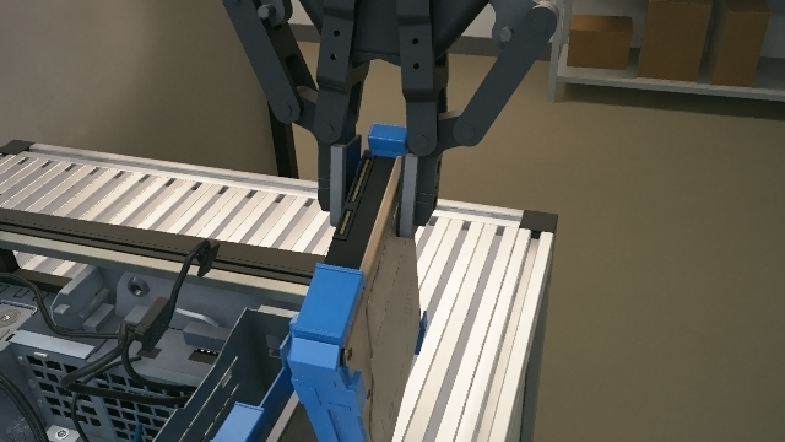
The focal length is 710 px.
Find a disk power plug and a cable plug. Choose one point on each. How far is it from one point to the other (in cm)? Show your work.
Disk power plug: at (145, 332), depth ≈ 36.7 cm
Cable plug: at (207, 260), depth ≈ 44.4 cm
Offset in the image plane ≈ 3.5 cm
Depth offset = 44.4 - 36.7 = 7.7 cm
Distance = sqrt(offset in the image plane^2 + depth offset^2) = sqrt(3.5^2 + 7.7^2) = 8.5 cm
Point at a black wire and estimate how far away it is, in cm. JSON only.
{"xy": [160, 386], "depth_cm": 45.6}
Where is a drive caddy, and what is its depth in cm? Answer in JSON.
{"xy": [371, 348], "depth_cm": 28.8}
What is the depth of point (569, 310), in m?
1.917
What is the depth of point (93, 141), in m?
1.522
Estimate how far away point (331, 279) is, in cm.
25.7
